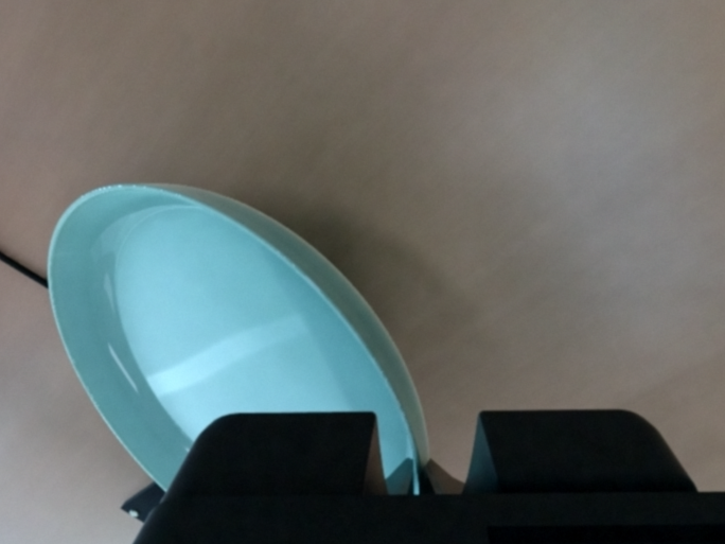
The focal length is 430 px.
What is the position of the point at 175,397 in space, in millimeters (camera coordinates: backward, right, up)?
(-230, -92, -63)

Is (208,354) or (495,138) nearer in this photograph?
(495,138)

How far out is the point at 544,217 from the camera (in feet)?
0.599

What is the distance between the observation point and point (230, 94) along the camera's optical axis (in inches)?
7.30

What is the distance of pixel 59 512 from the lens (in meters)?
0.377

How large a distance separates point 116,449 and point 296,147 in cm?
26.1

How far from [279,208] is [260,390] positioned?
3.25 inches

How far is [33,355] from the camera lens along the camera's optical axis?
11.37 inches

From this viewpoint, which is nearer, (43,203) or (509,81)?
(509,81)

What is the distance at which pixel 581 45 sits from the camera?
0.149m

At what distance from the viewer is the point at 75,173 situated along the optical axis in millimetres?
219

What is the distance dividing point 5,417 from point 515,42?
391 millimetres

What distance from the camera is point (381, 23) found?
160 millimetres

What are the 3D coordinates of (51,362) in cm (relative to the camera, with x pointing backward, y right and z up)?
(-28.9, -18.9, -5.5)

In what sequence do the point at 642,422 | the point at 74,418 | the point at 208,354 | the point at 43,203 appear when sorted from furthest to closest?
1. the point at 74,418
2. the point at 43,203
3. the point at 208,354
4. the point at 642,422

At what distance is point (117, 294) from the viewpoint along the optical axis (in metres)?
0.215

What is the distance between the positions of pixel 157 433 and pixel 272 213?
0.442ft

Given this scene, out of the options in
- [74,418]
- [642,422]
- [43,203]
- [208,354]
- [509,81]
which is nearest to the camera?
[642,422]

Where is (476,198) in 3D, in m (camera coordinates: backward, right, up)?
(-0.185, 0.051, 0.033)

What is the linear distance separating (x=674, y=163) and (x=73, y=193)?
0.899 feet

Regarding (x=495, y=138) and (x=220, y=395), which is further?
(x=220, y=395)

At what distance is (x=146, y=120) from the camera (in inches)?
7.82

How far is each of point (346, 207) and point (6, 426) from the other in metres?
0.304
